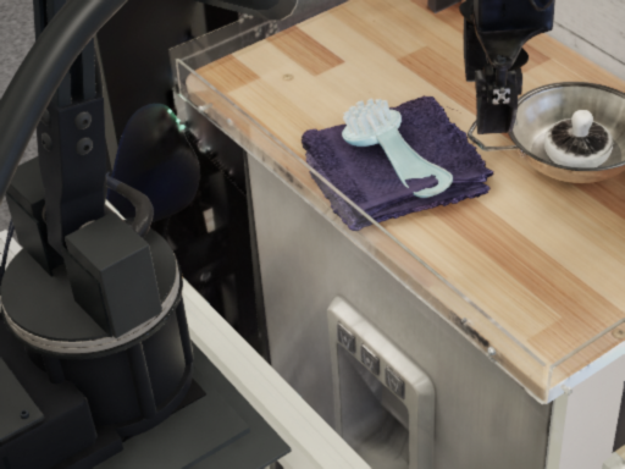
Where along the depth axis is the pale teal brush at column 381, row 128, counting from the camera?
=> Roughly 862 millimeters.
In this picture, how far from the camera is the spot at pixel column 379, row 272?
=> Roughly 879 millimeters.
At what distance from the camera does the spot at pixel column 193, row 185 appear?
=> Roughly 1355 millimeters.
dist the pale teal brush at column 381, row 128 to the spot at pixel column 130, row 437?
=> Roughly 285 millimeters.
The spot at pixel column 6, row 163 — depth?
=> Roughly 335 millimeters.
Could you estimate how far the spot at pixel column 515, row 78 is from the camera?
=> Roughly 769 millimeters.
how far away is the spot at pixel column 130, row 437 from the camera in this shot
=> Roughly 697 millimeters.
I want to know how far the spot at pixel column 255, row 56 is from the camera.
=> Roughly 982 millimeters.
